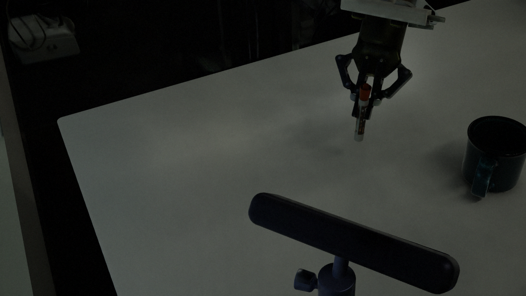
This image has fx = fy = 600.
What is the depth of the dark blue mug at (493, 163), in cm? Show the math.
Real size ≈ 13.2 cm
Edges: (489, 192), (501, 116)
Size in pixels = sqrt((501 - 489)^2 + (192 - 116)^2) = 77 px
Distance = focal length * real size / size in pixels = 600 * 13.2 / 77 = 102.9 cm
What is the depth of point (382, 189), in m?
1.030
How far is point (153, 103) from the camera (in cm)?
125.6
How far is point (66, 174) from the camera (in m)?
2.357
